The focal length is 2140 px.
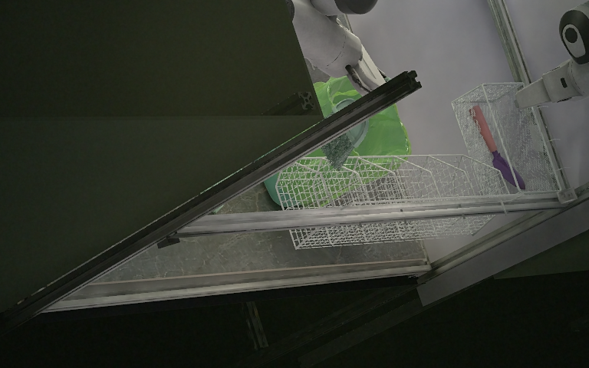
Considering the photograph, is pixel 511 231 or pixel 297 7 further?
pixel 511 231

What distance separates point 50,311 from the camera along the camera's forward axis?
404.8cm

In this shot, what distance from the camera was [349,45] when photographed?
391.6 centimetres

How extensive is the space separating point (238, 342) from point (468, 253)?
859 mm

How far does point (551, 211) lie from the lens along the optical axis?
462.5cm

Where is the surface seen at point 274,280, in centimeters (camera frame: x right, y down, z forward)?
(-4.2, 20.1, 446.8)

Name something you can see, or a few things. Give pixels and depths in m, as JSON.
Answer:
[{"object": "white wire basket", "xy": [445, 162], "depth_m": 4.432}, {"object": "white mesh basket", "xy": [534, 128], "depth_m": 4.650}]

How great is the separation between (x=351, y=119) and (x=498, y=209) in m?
1.053

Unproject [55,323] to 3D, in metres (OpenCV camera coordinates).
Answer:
(-0.560, 0.326, 5.021)

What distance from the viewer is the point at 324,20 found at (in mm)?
3883

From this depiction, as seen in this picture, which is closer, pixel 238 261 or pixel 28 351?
pixel 238 261

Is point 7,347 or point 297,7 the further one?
point 7,347

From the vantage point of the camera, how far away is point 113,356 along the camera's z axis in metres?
5.103

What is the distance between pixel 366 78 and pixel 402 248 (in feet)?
3.096

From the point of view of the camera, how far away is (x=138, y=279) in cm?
417.9

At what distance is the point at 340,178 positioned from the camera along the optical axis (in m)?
4.297

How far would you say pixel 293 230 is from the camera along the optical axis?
14.928 ft

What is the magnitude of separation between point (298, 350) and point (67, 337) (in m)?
0.761
